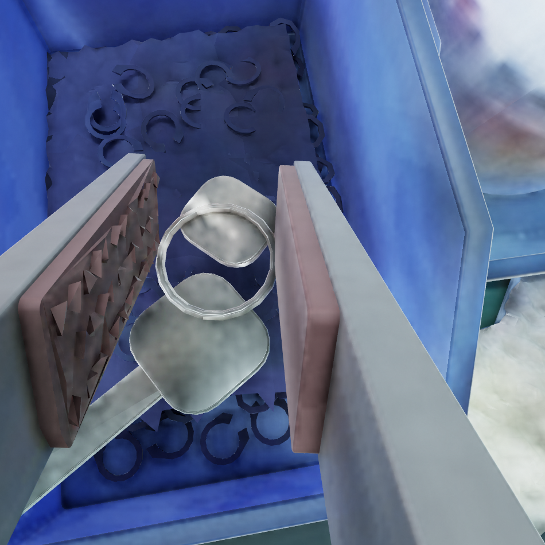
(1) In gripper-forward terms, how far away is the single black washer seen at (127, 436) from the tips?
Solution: Looks like 20 mm.
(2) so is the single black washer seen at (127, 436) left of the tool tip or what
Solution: Yes
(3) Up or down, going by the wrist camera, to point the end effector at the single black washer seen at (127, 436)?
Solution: Down, as the camera sees it.
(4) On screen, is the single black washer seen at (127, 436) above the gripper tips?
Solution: No.
